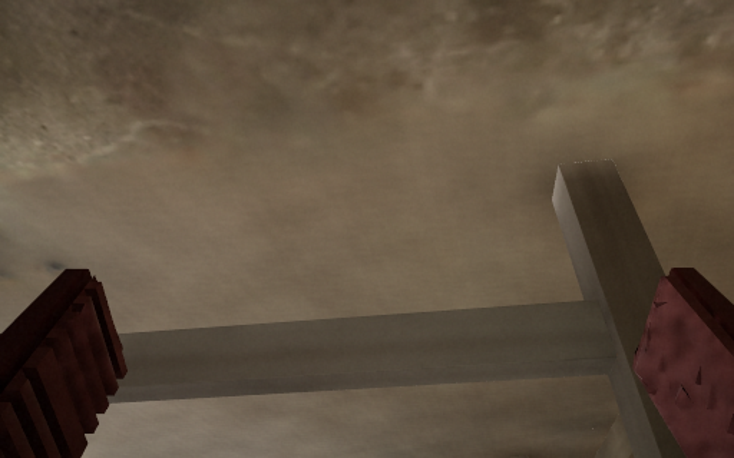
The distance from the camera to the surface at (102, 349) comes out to 9 cm.
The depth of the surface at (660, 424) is 41 cm.
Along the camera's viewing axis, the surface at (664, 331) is 9 cm out.
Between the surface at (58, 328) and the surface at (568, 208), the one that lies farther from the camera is the surface at (568, 208).
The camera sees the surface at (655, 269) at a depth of 50 cm.
